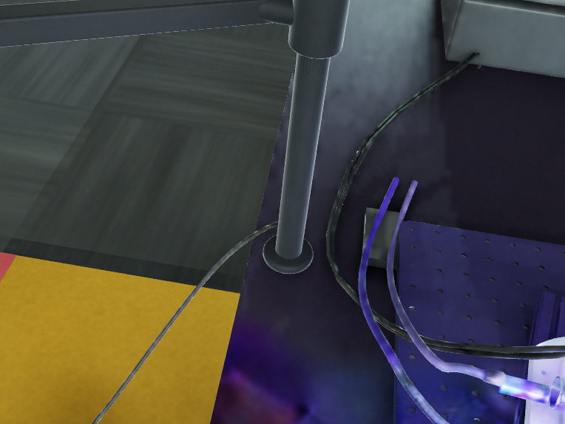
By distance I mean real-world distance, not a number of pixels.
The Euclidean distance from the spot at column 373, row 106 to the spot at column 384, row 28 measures 208 mm.
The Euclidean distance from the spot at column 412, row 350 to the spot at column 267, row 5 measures 302 mm.
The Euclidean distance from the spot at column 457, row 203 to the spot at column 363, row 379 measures 254 mm.
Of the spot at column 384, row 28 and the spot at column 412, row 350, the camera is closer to the spot at column 412, row 350.
